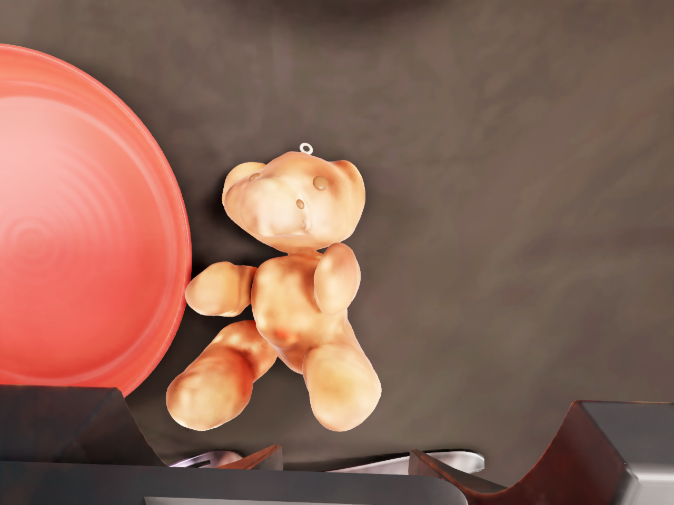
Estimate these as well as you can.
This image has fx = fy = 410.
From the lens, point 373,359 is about 21 centimeters away.
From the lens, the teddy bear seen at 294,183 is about 16 centimeters away.
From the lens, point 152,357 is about 20 centimeters away.
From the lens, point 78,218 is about 21 centimeters away.
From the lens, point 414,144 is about 20 centimeters away.
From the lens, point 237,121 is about 20 centimeters away.
